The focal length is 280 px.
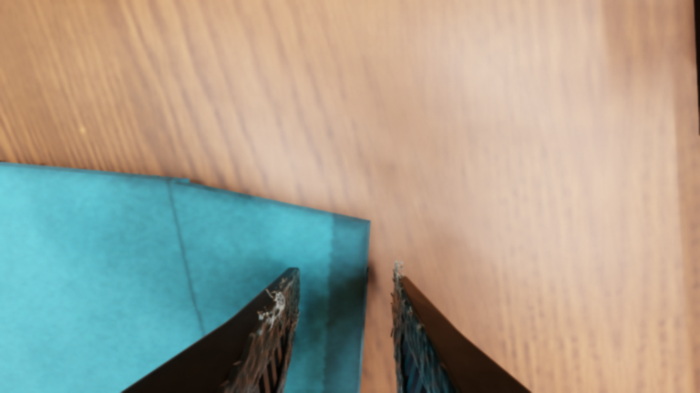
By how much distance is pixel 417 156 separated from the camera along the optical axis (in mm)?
105

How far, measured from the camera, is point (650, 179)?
0.349 ft

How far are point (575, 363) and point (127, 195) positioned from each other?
190 mm

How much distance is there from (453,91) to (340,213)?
6.2 centimetres

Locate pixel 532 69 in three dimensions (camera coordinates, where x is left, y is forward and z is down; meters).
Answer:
(-0.067, 0.101, -0.046)

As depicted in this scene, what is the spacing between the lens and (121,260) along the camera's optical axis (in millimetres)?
104

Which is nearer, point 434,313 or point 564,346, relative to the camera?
point 434,313

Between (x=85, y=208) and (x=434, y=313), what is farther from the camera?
(x=85, y=208)

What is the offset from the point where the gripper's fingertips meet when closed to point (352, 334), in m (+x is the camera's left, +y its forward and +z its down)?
(-0.002, 0.012, 0.023)

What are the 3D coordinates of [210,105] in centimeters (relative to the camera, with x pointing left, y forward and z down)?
(5.2, 10.2, -3.4)

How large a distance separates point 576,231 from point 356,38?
0.11 metres

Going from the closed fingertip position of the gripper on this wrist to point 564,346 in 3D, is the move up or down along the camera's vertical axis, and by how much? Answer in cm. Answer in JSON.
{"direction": "down", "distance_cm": 3.1}

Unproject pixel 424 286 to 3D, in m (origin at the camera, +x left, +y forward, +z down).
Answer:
(-0.030, 0.112, 0.036)

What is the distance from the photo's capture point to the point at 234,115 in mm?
103

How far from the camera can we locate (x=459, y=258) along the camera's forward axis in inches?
4.34

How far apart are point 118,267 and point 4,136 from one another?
64 millimetres

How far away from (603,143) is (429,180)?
0.219 ft

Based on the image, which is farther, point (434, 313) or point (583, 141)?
point (583, 141)

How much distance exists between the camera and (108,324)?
107 millimetres

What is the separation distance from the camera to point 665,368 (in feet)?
0.38

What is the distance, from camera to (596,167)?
4.16 inches

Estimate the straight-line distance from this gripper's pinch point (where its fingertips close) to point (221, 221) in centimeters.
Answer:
5.1

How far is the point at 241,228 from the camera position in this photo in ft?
0.34

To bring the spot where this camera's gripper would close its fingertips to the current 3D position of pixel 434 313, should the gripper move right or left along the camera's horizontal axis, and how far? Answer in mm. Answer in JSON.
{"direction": "right", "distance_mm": 22}

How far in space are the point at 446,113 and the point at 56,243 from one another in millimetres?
152
